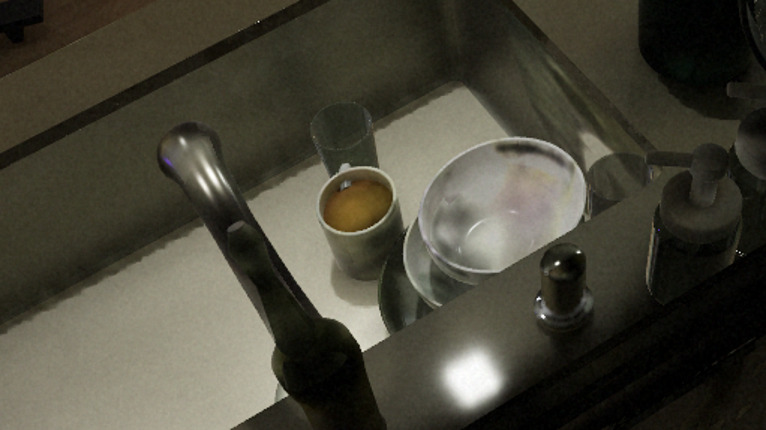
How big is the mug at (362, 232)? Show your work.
Physical size ~ 12.8 cm
Endpoints: (347, 163), (373, 279)
Apparent size = sqrt((373 - 347)**2 + (279 - 163)**2) = 119 px
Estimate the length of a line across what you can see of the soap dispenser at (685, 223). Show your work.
Physical size ~ 6.1 cm
Endpoints: (652, 224), (741, 223)
Apparent size = sqrt((741 - 652)**2 + (224 - 223)**2) = 89 px
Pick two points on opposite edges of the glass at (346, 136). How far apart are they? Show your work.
Physical size ~ 6.4 cm
Endpoints: (314, 143), (373, 132)
Apparent size = sqrt((373 - 314)**2 + (143 - 132)**2) = 60 px
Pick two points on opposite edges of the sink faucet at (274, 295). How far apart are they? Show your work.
Physical size ~ 9.0 cm
Endpoints: (237, 221), (305, 355)
Apparent size = sqrt((305 - 237)**2 + (355 - 221)**2) = 150 px
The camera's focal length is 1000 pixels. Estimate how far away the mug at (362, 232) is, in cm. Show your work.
Distance from the camera = focal length * physical size / apparent size = 1000 * 12.8 / 119 = 107.6 cm
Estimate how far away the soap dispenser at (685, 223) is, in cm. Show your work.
Distance from the camera = focal length * physical size / apparent size = 1000 * 6.1 / 89 = 68.5 cm
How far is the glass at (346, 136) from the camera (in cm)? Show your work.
Distance from the camera = focal length * physical size / apparent size = 1000 * 6.4 / 60 = 106.7 cm
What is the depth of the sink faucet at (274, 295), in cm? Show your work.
Distance from the camera = focal length * physical size / apparent size = 1000 * 9.0 / 150 = 60.0 cm
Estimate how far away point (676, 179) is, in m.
0.71
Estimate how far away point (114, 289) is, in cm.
113.2
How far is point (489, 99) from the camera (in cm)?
119.7
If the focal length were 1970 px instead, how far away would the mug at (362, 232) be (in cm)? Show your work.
Distance from the camera = focal length * physical size / apparent size = 1970 * 12.8 / 119 = 211.9 cm
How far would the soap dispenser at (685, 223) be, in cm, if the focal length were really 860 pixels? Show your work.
Distance from the camera = focal length * physical size / apparent size = 860 * 6.1 / 89 = 58.9 cm
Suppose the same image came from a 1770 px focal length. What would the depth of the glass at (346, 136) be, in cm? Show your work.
Distance from the camera = focal length * physical size / apparent size = 1770 * 6.4 / 60 = 188.8 cm
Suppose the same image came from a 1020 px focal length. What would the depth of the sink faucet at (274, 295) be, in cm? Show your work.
Distance from the camera = focal length * physical size / apparent size = 1020 * 9.0 / 150 = 61.2 cm
